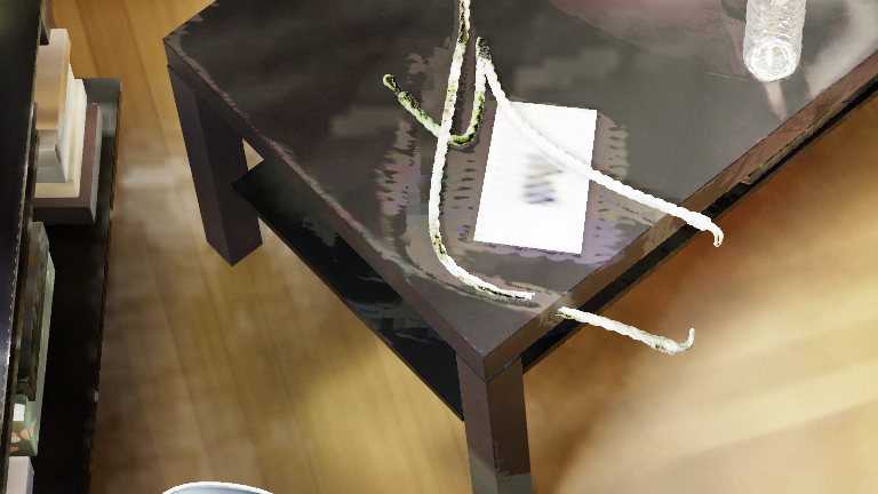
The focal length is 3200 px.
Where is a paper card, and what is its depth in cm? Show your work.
Position in the image: (556, 197)
Endpoints: (485, 171), (587, 188)
Apparent span = √((587 - 485)² + (188 - 171)²) = 103 px
True span ≈ 11.1 cm
Depth = focal length · true span / apparent span = 3200 · 11.1 / 103 = 344.9 cm
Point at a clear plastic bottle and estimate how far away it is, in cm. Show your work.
Position in the image: (783, 30)
Endpoints: (744, 37), (801, 42)
Apparent span = √((801 - 744)² + (42 - 37)²) = 57 px
True span ≈ 6.1 cm
Depth = focal length · true span / apparent span = 3200 · 6.1 / 57 = 342.5 cm
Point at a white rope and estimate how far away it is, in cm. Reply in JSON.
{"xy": [486, 62], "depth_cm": 350.7}
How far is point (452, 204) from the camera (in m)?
3.420
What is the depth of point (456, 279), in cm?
336.9
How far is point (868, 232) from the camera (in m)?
3.885
